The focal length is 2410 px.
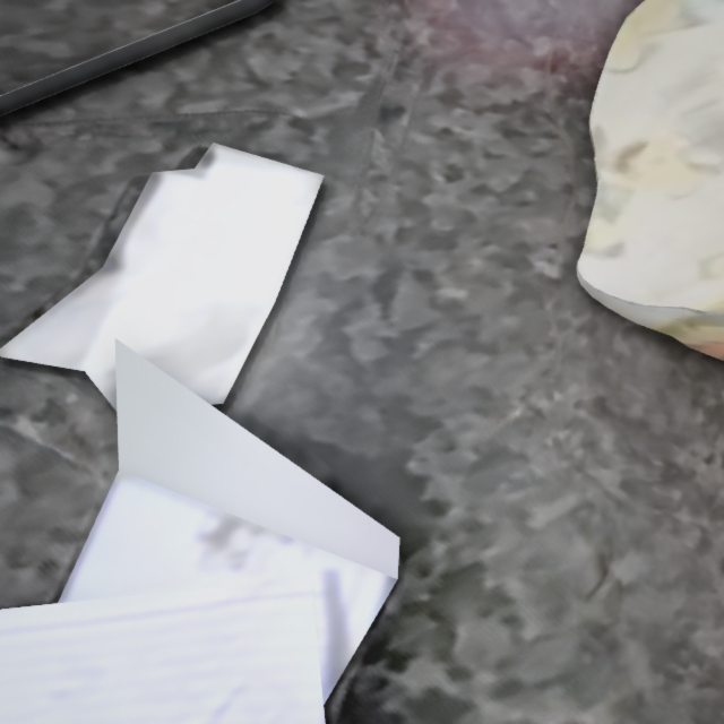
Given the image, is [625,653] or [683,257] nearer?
[625,653]

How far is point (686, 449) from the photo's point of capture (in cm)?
93.4

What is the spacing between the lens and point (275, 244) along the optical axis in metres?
0.954

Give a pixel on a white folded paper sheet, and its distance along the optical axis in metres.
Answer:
(243,516), 0.905 metres

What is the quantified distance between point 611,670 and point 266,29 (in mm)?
306

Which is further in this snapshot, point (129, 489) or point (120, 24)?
point (120, 24)

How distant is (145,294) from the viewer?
3.080 feet

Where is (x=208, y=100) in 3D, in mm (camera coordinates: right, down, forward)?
(-63, -107, 987)

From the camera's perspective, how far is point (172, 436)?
906mm

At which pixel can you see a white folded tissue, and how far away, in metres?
[199,270], 0.946 metres

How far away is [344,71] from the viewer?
99.9cm

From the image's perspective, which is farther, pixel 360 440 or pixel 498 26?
pixel 498 26

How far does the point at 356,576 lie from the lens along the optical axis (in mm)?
899

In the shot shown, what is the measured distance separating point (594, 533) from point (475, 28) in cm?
23.1

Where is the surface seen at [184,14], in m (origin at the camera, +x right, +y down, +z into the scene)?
(-0.074, -0.145, 1.005)

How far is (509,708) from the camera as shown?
0.882 metres

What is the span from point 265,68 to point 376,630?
24.9 centimetres

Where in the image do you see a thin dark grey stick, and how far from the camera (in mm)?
(82, 76), 980 mm

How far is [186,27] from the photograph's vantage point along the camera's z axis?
993 millimetres

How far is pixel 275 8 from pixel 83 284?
15.5 cm
